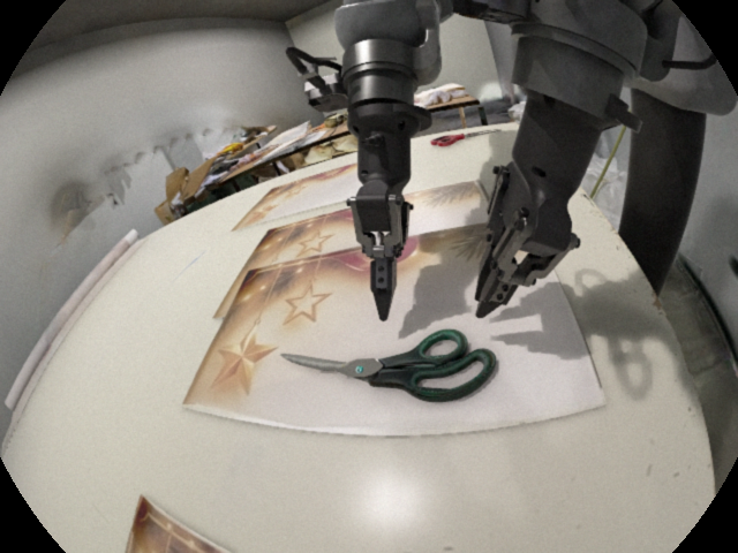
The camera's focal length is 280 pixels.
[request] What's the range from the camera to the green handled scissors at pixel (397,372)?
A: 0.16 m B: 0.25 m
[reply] B
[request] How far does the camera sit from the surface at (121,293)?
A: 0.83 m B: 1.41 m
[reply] A
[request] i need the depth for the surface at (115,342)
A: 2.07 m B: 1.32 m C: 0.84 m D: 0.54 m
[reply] D
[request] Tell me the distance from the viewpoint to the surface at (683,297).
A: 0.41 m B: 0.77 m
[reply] B
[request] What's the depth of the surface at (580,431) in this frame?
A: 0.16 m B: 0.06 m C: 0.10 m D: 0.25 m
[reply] A
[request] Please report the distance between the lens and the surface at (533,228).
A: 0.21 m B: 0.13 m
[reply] B
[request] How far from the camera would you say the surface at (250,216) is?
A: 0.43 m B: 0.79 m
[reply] B
